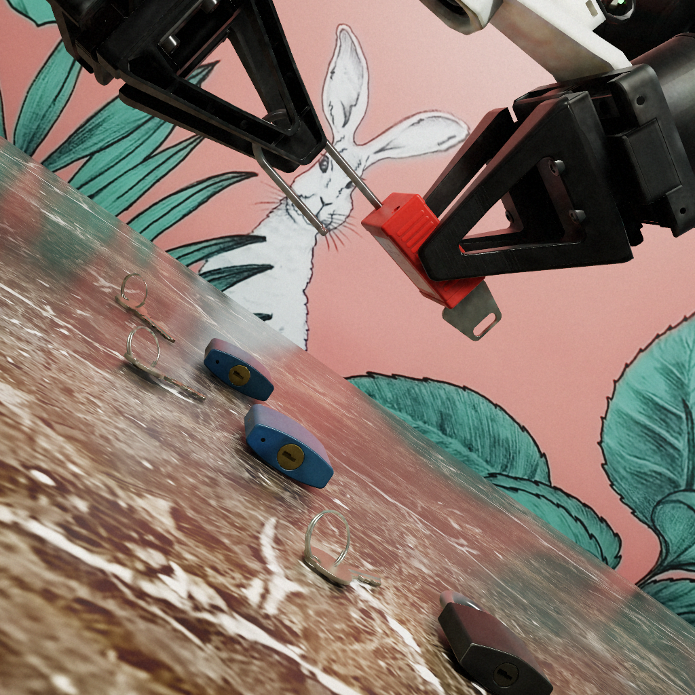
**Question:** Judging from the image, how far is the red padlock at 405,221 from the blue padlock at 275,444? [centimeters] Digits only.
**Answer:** 10.1

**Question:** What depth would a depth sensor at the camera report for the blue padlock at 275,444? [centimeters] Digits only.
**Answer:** 32.5

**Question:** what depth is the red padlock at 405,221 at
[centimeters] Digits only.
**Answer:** 32.4

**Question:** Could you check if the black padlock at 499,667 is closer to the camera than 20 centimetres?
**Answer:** Nope

